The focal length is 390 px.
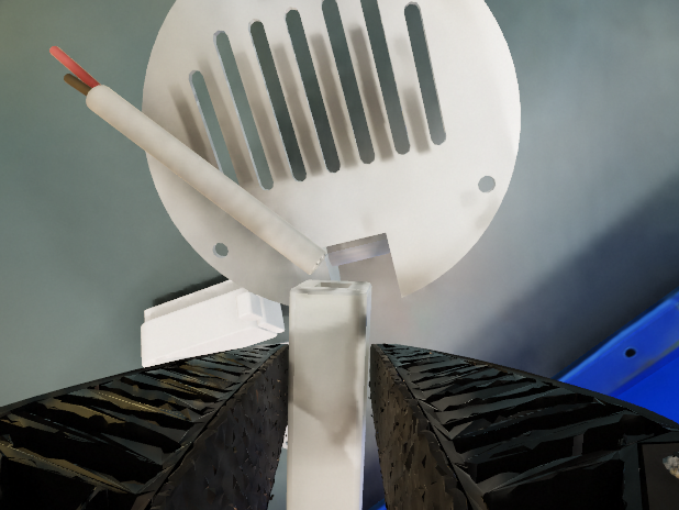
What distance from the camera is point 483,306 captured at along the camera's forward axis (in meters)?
0.204

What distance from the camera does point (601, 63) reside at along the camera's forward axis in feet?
0.550

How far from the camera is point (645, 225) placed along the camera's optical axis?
0.185 m

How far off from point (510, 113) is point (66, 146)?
8.47 inches

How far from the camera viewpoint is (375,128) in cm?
7.6

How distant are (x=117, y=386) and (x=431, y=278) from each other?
59 mm

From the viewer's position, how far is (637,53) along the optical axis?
165 millimetres

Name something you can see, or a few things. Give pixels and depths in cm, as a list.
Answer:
- white slotted fixture [392,199]: 8.0 cm

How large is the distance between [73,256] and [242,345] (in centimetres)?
10.8

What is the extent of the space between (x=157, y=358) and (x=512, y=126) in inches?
7.22

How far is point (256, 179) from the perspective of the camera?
0.081 metres

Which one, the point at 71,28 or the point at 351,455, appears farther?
the point at 71,28

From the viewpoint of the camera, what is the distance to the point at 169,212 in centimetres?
8.4

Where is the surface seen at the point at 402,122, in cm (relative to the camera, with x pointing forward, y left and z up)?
(18.2, -2.9, 6.2)

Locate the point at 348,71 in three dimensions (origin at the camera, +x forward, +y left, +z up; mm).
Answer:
(178, -4, 83)

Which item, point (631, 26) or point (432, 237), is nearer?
point (432, 237)

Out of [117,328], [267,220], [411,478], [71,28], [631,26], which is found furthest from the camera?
[117,328]

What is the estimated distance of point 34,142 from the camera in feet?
0.663
